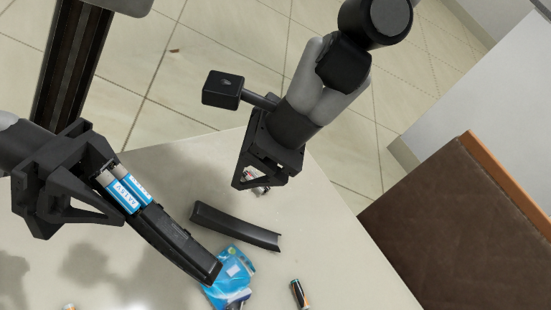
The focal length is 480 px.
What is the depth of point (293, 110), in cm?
52.7
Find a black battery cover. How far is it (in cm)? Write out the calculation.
Pixel: (240, 232)
Endpoints: (191, 209), (277, 245)
Size in the image = √((277 - 191)² + (245 - 209)²) = 93 px
Physical size ≈ 15.5 cm
Distance = focal length × physical size / size in the image = 480 × 15.5 / 93 = 80.0 cm
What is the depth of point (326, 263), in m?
0.840
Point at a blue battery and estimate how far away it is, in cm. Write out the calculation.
Pixel: (133, 204)
Endpoints: (99, 172), (136, 210)
Size in the image = √((136 - 99)² + (210 - 172)²) = 53 px
Physical size ≈ 5.0 cm
Distance = focal length × physical size / size in the image = 480 × 5.0 / 53 = 45.3 cm
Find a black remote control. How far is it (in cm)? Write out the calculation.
Pixel: (159, 230)
Endpoints: (143, 238), (167, 213)
Size in the image = √((167 - 143)² + (238 - 213)²) = 35 px
Physical size ≈ 3.4 cm
Distance = focal length × physical size / size in the image = 480 × 3.4 / 35 = 46.6 cm
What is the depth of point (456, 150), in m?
0.934
